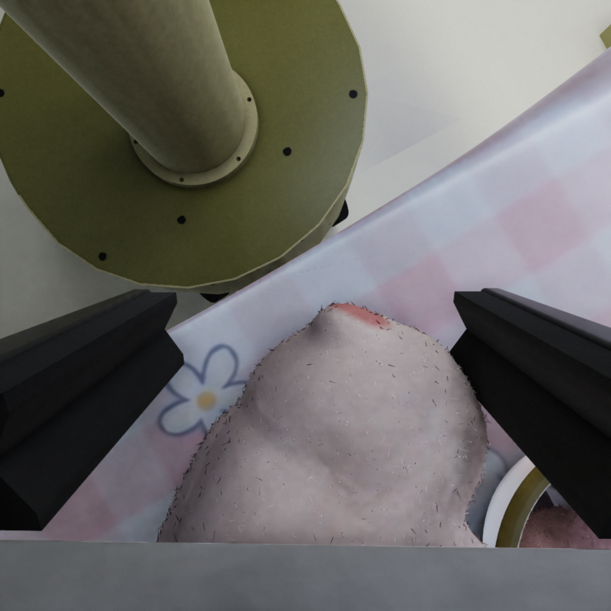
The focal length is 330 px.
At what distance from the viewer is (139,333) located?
0.07 metres

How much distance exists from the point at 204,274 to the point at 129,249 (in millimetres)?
120

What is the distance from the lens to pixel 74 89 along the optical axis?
50.6cm

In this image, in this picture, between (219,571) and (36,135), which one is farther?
(36,135)

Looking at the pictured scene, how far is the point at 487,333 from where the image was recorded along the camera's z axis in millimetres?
77

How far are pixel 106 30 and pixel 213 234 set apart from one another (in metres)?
0.27

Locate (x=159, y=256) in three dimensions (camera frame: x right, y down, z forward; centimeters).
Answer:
(-21.8, -7.3, 49.8)

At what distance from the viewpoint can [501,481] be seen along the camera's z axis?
121mm

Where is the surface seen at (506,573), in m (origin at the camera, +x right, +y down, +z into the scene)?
(0.012, 0.016, 0.019)

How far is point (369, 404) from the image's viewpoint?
0.222ft

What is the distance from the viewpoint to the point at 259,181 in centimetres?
49.7

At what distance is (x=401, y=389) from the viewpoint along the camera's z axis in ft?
0.23

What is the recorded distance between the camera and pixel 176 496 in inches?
2.90

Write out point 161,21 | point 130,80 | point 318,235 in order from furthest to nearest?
point 318,235
point 130,80
point 161,21

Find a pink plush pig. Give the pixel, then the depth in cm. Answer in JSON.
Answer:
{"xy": [332, 450], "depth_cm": 6.6}

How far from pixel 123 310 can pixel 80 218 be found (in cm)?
53.6

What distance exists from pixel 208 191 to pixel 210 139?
0.09 metres

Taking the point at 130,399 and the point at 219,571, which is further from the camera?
the point at 130,399
